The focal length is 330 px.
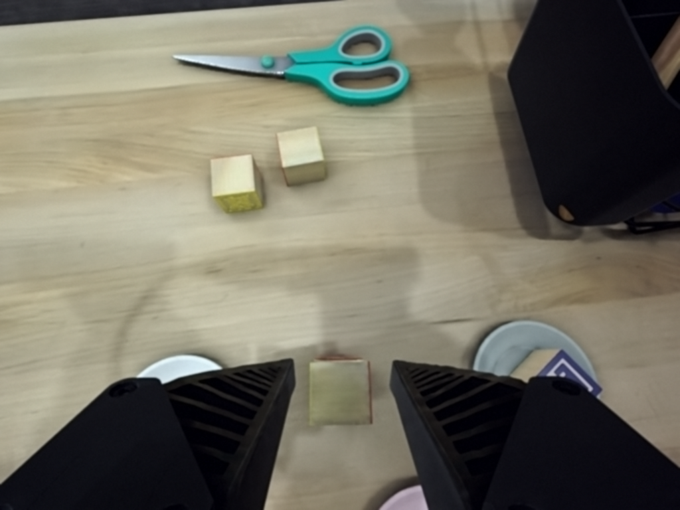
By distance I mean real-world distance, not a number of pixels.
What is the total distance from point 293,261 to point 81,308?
15.1cm

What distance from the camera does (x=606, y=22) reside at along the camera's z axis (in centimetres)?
15.0

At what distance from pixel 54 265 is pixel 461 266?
29.8cm

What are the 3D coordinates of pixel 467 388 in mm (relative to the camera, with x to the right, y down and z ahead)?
(44, 46, 112)

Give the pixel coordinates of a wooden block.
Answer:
(301,163)

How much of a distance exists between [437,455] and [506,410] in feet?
0.09

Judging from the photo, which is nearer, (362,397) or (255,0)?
(362,397)

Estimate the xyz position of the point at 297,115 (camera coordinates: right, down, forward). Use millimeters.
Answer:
(-36, -118, 278)

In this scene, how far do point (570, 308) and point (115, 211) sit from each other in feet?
1.13

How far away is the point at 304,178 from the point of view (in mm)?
251

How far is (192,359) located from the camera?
208 millimetres

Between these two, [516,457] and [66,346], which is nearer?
[516,457]

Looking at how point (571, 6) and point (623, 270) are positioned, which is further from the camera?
point (623, 270)

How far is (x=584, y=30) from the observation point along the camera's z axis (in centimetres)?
16.5

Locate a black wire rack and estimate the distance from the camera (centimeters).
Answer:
(660, 226), 22.6 centimeters

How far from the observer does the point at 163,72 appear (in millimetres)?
289

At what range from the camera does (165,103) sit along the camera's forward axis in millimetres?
280

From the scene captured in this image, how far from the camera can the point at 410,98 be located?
0.932ft

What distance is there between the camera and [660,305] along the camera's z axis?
234 millimetres

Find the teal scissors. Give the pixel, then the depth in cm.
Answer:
[333,58], 28.3 cm
